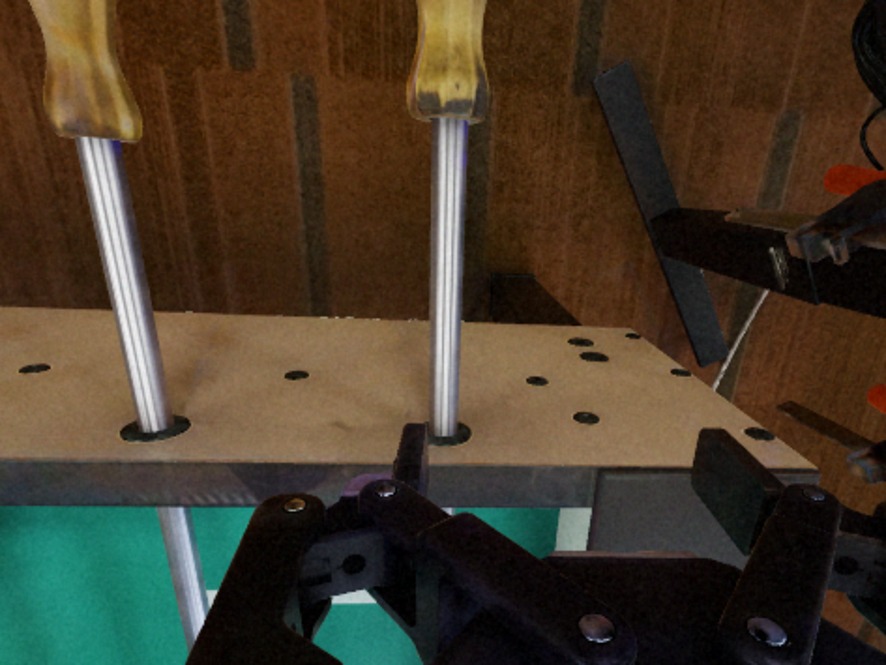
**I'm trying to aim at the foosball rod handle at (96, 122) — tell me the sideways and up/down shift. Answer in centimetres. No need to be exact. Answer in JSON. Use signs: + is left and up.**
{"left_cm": 18, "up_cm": 10}

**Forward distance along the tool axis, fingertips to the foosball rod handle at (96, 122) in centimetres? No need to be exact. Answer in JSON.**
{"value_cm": 8}

